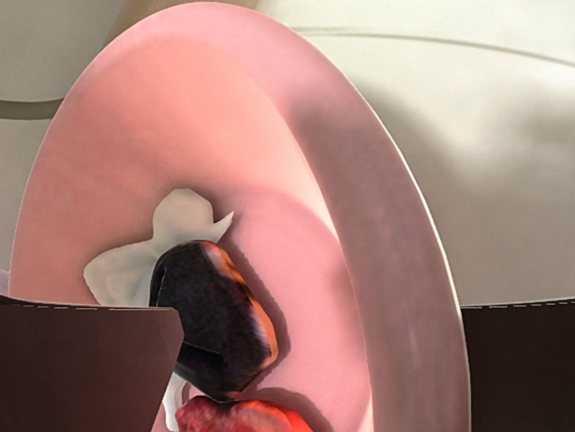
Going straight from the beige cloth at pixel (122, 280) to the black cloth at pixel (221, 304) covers 0.108 m.
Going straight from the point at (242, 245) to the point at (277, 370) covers 0.083 m.
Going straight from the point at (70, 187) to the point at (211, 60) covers 0.175 m.
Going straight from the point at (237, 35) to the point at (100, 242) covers 0.221 m.
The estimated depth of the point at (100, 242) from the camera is 0.244 m.
